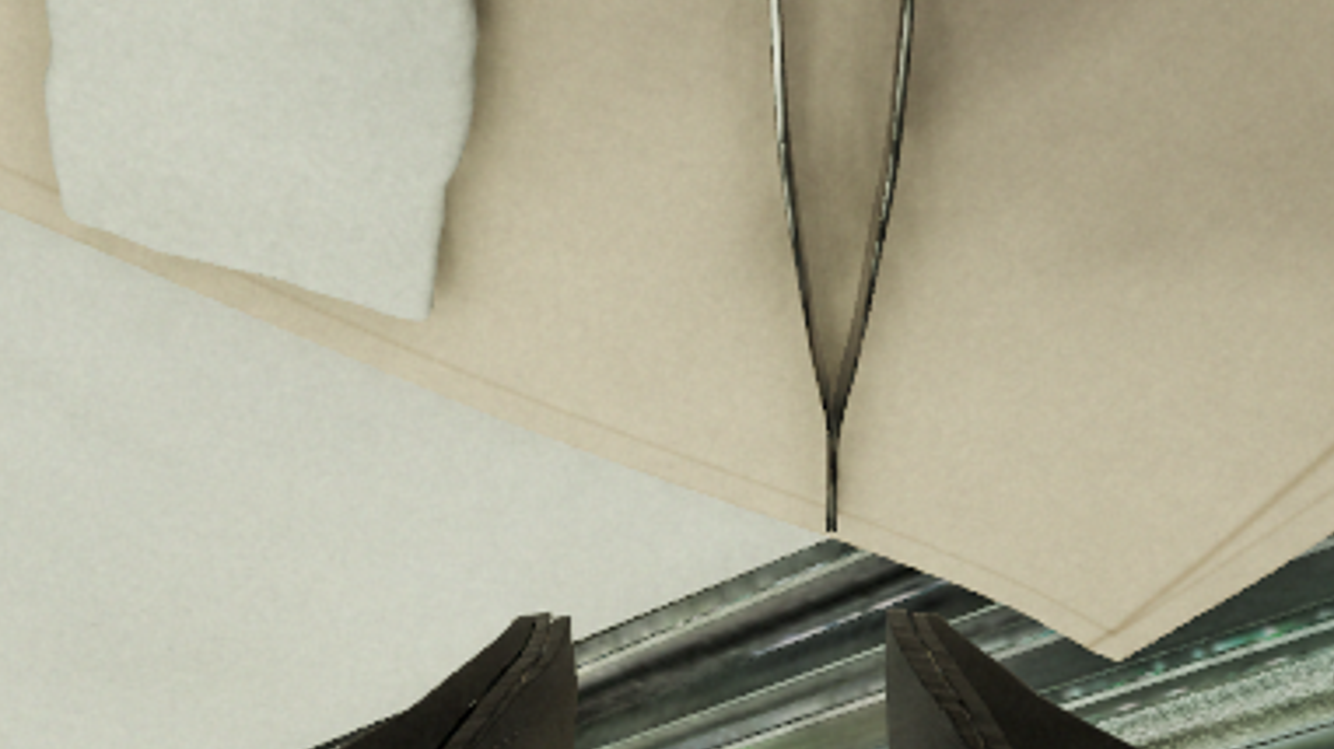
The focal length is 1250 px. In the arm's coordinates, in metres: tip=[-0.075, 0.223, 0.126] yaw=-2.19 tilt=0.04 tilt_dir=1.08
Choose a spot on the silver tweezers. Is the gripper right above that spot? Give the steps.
Silver tweezers: at (884, 187)
Where the gripper would land: (740, 212)
Offset right in the image ≈ 0.020 m
Offset up in the image ≈ 0.011 m
Image right, in the arm's axes = (cos(yaw), sin(yaw)) = (cos(-2.19), sin(-2.19)) = (-0.580, -0.814)
Image up, in the arm's axes = (-sin(yaw), cos(yaw)) = (0.814, -0.580)
Move = offset right × image right + offset up × image up = 0.020 × (-0.580, -0.814) + 0.011 × (0.814, -0.580) = (-0.003, -0.023) m
New position = tip + move = (-0.075, 0.223) + (-0.003, -0.023) = (-0.078, 0.200) m
Distance to move = √((-0.003)² + (-0.023)²) = 0.023 m
Lined up (within 0.02 m)? 0.023 ≥ 0.02, so no
